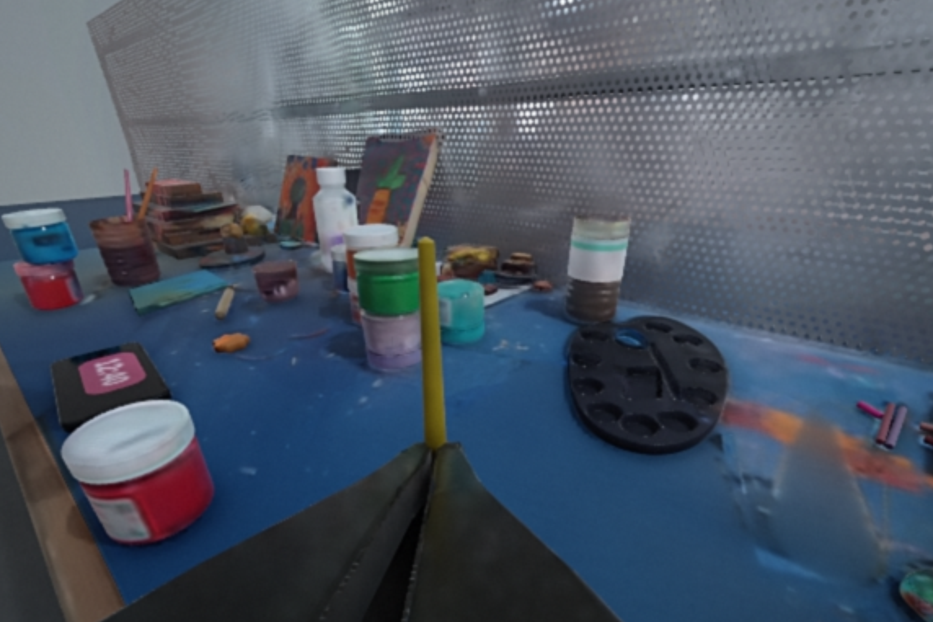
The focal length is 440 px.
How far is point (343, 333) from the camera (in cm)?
50.8
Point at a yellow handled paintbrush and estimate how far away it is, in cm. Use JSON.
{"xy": [436, 382], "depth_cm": 9.2}
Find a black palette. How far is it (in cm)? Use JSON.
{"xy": [658, 387], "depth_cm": 38.4}
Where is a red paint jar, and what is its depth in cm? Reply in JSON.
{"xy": [185, 497], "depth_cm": 24.8}
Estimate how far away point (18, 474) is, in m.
0.304
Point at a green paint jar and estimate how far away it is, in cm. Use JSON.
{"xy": [382, 297], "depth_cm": 39.0}
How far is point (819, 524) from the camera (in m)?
0.255
